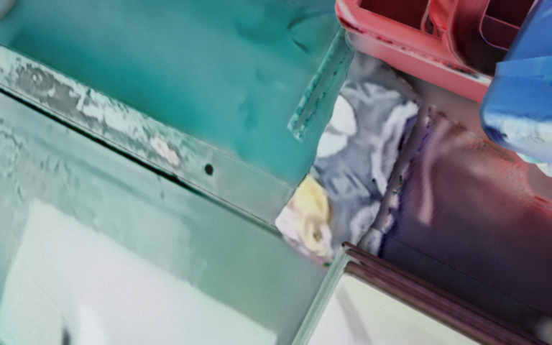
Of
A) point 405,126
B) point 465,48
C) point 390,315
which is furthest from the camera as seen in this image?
point 405,126

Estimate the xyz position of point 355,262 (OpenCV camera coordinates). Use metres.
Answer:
(0.047, 0.053, 0.218)

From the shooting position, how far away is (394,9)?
0.822 feet

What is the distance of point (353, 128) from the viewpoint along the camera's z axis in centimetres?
25.4

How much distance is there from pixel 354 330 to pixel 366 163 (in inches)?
4.46

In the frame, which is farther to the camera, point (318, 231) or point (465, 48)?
point (318, 231)

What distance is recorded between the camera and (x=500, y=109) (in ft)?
0.375

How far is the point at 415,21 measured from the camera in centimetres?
24.8

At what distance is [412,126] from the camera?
0.246 meters

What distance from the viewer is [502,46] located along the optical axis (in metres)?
0.174

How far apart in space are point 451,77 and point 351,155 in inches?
3.04

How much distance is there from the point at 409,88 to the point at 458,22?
9.5cm

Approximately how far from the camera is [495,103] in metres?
0.118

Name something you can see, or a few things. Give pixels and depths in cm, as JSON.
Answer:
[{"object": "translucent green strip", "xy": [327, 57], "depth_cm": 25.7}]

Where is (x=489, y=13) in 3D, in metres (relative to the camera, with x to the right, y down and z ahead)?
(0.110, -0.082, 0.192)

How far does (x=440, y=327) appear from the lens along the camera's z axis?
16.9 centimetres

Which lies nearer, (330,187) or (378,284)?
(378,284)
